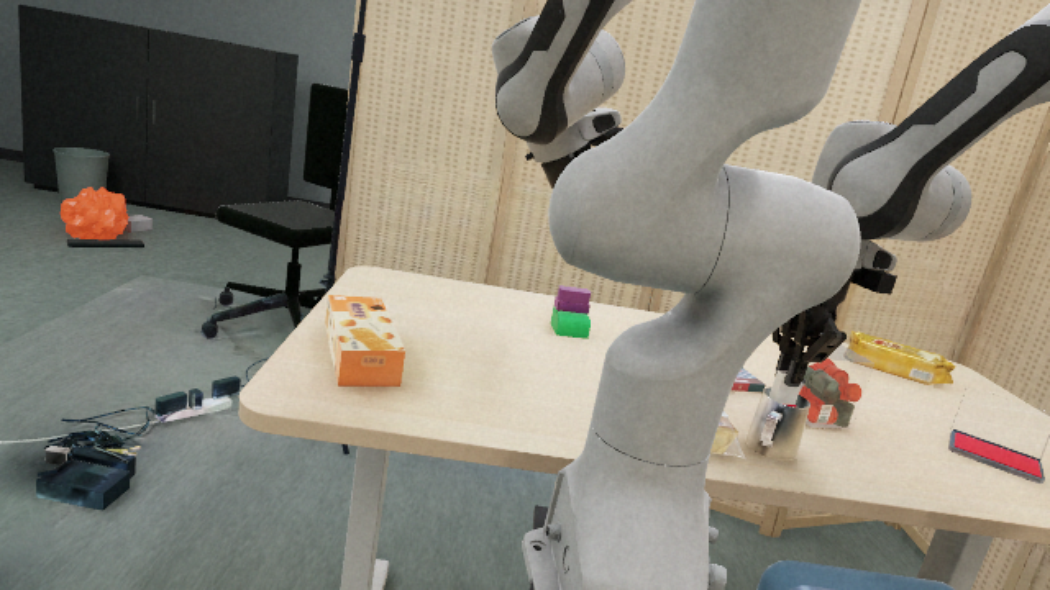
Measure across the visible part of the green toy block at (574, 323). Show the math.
Physical span ≈ 7.4 cm
Endpoints: (551, 319), (590, 327)
Apparent span = √((590 − 551)² + (327 − 319)²) = 40 px
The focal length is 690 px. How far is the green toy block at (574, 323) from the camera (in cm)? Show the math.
Distance from the camera = focal length × physical span / apparent span = 690 × 7.4 / 40 = 127.7 cm
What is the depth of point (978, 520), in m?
0.882
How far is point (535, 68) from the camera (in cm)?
75.2
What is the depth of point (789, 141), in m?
1.821
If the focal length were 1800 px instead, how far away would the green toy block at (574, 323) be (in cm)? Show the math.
Distance from the camera = focal length × physical span / apparent span = 1800 × 7.4 / 40 = 333.0 cm
